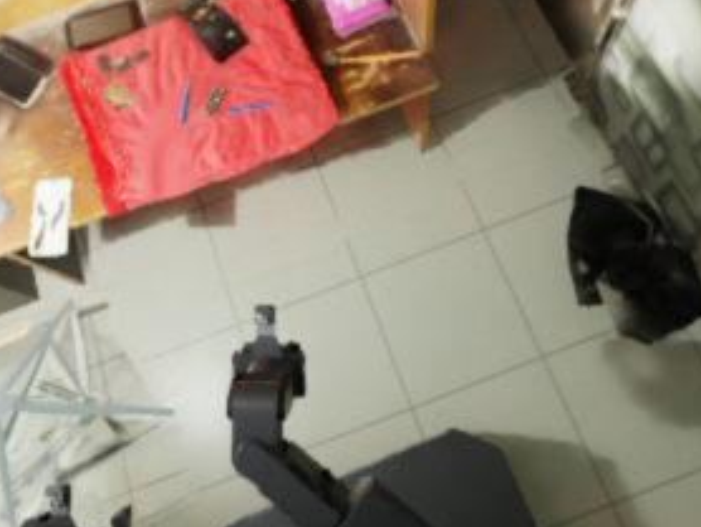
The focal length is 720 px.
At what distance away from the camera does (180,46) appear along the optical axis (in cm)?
132.6

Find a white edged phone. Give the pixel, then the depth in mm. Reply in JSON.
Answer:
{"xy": [3, 69], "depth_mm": 1345}

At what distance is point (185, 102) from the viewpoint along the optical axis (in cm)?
129.5

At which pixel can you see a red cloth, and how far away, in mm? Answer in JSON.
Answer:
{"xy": [122, 162], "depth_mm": 1279}

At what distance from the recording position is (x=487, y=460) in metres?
1.457

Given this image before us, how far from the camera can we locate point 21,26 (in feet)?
4.551

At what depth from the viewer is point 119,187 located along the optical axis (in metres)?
1.276

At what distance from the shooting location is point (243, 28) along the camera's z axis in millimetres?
1329

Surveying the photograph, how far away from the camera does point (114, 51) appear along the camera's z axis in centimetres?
132.7

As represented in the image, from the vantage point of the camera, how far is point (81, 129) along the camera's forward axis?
4.309 feet
